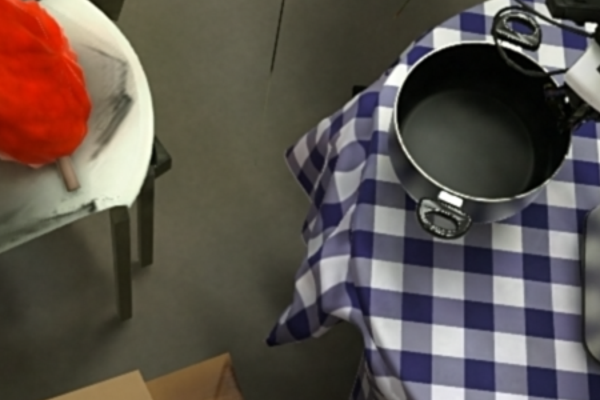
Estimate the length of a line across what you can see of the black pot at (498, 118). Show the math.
Actual size ≈ 25.2 cm
Edges: (440, 48), (514, 214)
Size in pixels = sqrt((514 - 440)^2 + (214 - 48)^2) = 182 px
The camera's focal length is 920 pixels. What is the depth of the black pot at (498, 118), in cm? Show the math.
Depth = focal length * actual size / size in pixels = 920 * 25.2 / 182 = 127.4 cm
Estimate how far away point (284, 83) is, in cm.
231.7
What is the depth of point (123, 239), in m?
1.553
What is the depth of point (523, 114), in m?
1.361
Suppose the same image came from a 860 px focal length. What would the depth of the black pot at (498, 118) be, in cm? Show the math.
Depth = focal length * actual size / size in pixels = 860 * 25.2 / 182 = 119.1 cm
